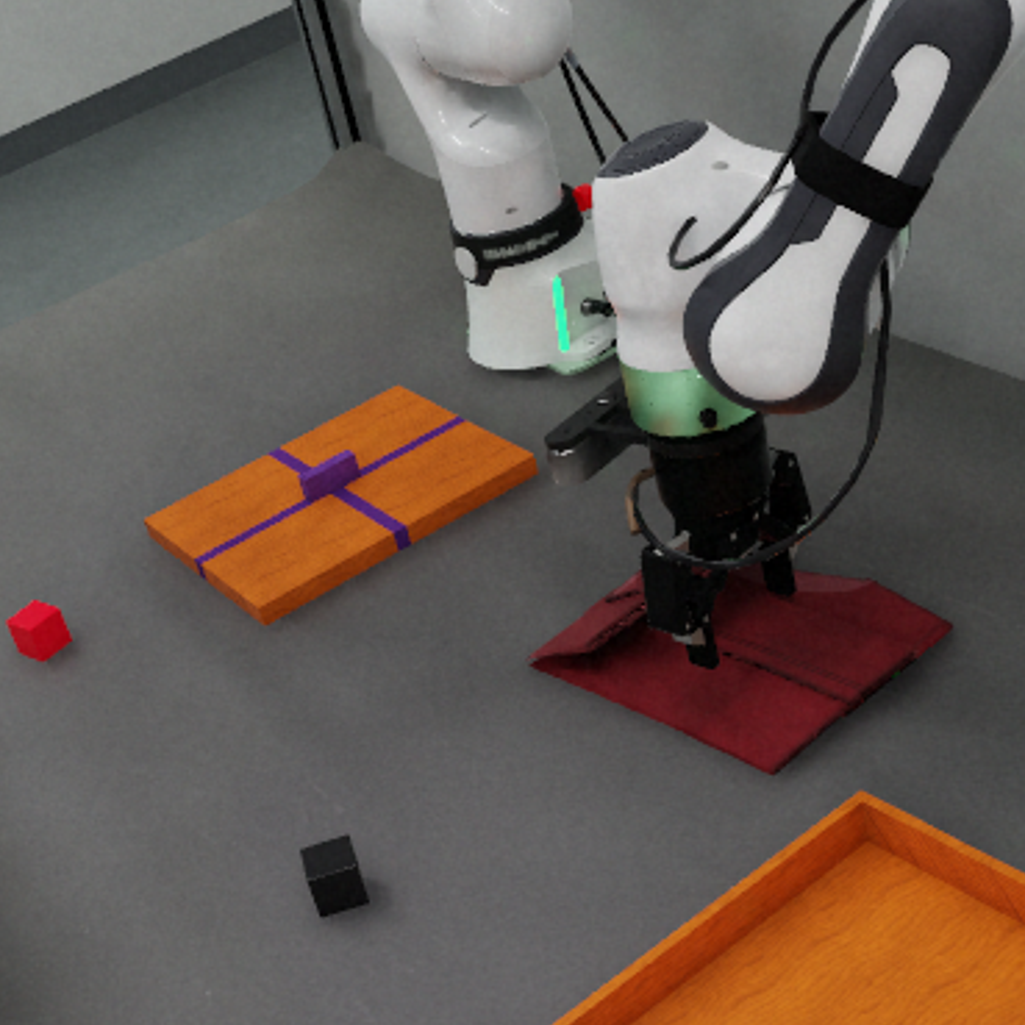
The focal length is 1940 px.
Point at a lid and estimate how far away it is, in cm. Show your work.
Location: (304, 543)
Endpoints: (200, 574), (477, 427)
Apparent size = sqrt((477 - 200)**2 + (574 - 427)**2) = 314 px
Actual size ~ 30.5 cm
Distance from the camera = focal length * actual size / apparent size = 1940 * 30.5 / 314 = 188.4 cm
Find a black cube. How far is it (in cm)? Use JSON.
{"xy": [329, 873], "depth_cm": 134.3}
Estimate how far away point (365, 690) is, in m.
1.575
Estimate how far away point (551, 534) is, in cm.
169.0
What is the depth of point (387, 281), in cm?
221.8
